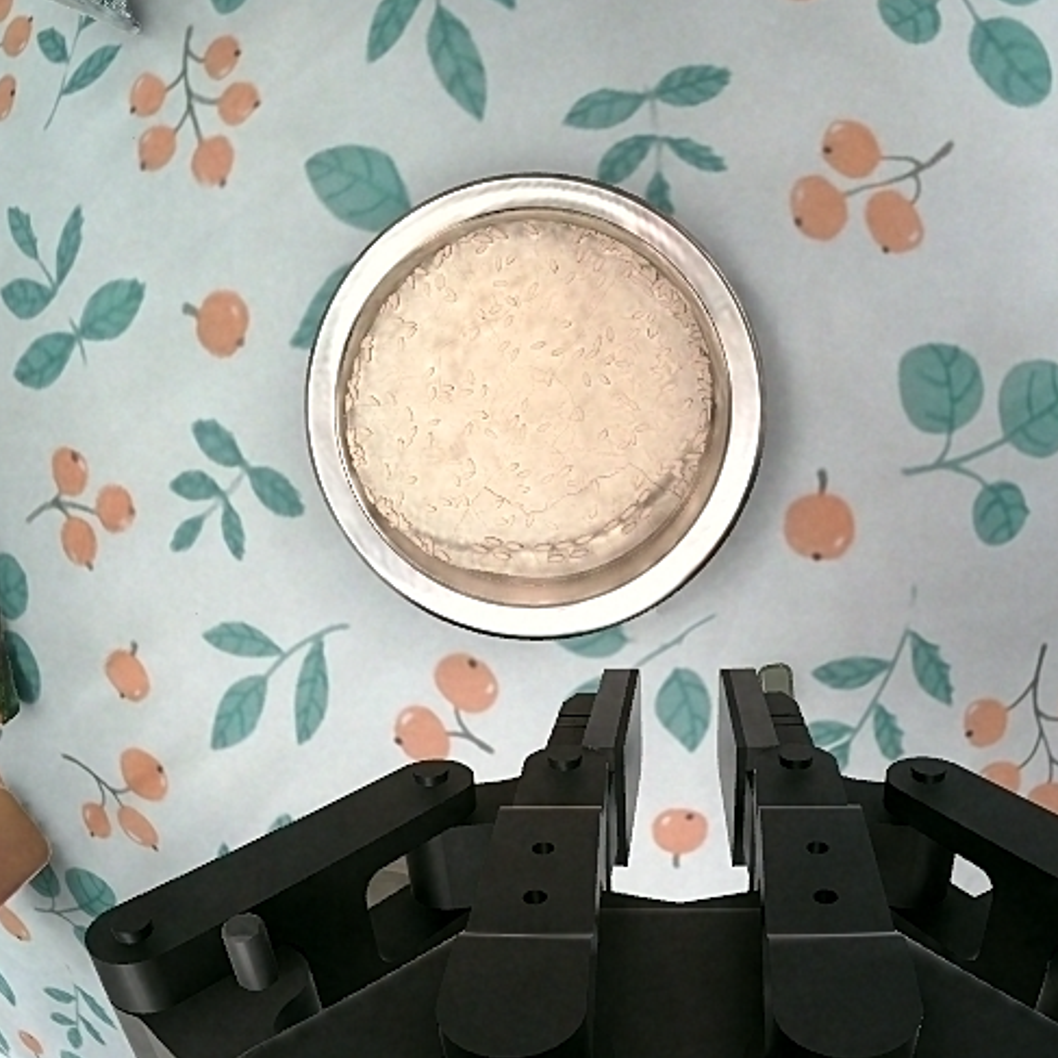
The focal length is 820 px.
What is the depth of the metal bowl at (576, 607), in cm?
24.0
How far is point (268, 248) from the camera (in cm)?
25.7
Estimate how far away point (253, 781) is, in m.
0.300
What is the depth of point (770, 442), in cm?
26.6
